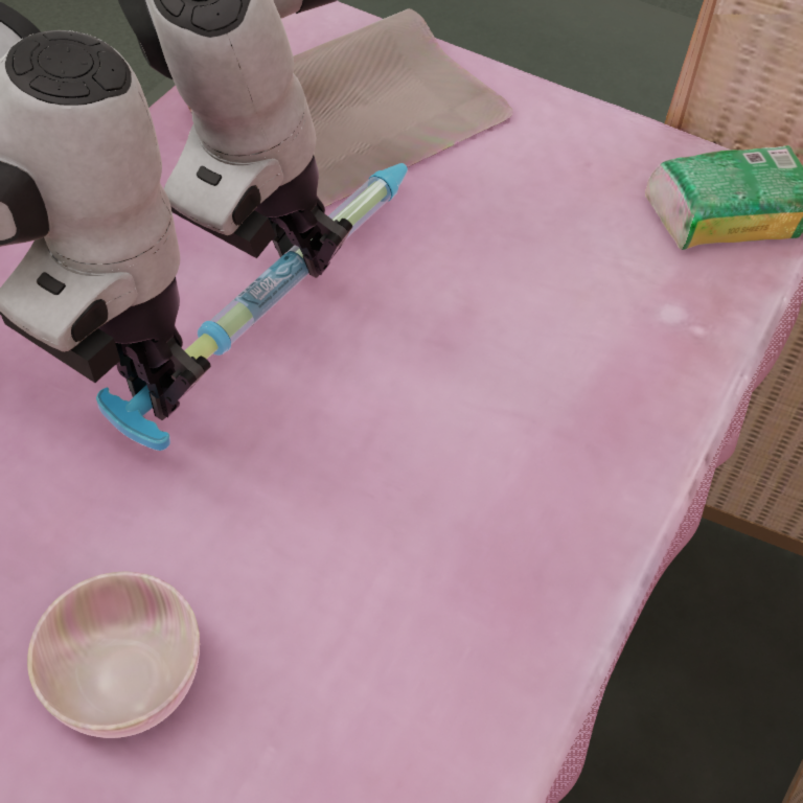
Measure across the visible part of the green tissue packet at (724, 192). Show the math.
Real size ≈ 9.8 cm
Opposite edges: (720, 150), (730, 242)
Apparent size = √((730 - 720)² + (242 - 150)²) = 93 px
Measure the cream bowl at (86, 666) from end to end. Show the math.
Real size ≈ 12.2 cm
Opposite edges: (76, 730), (153, 576)
Apparent size = √((153 - 76)² + (730 - 576)²) = 172 px
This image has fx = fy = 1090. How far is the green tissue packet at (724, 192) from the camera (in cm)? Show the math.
Depth = focal length · real size / apparent size = 1090 · 9.8 / 93 = 114.9 cm
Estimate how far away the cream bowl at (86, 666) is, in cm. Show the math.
Depth = focal length · real size / apparent size = 1090 · 12.2 / 172 = 77.3 cm
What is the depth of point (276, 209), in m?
0.89
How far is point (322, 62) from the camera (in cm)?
124.9
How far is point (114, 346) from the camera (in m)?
0.75
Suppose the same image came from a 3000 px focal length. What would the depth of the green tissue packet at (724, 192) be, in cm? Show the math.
Depth = focal length · real size / apparent size = 3000 · 9.8 / 93 = 316.1 cm
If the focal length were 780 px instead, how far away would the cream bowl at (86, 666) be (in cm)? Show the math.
Depth = focal length · real size / apparent size = 780 · 12.2 / 172 = 55.3 cm
